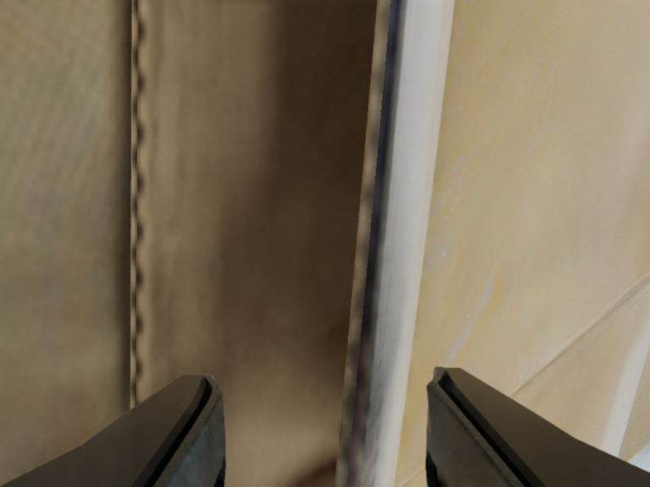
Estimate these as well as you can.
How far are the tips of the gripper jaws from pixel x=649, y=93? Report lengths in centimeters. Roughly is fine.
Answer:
23
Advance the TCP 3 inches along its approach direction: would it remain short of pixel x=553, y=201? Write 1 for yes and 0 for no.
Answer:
1
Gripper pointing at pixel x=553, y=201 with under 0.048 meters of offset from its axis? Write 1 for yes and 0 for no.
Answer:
0
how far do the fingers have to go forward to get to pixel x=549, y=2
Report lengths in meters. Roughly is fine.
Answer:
0.11
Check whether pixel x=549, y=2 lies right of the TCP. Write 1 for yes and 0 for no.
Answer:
1
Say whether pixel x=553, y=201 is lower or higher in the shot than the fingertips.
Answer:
higher
